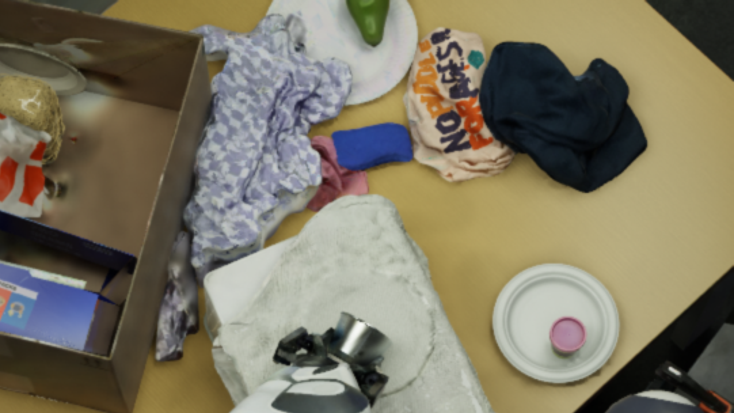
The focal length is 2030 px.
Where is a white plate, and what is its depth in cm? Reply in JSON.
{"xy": [517, 303], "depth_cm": 284.7}
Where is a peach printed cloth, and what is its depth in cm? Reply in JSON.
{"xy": [442, 109], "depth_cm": 291.8}
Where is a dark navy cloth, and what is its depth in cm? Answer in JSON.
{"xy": [520, 78], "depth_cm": 289.3}
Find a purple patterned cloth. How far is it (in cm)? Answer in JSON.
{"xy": [234, 213], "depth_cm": 280.1}
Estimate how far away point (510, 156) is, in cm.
291.4
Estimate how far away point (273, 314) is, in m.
2.673
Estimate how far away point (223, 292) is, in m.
2.693
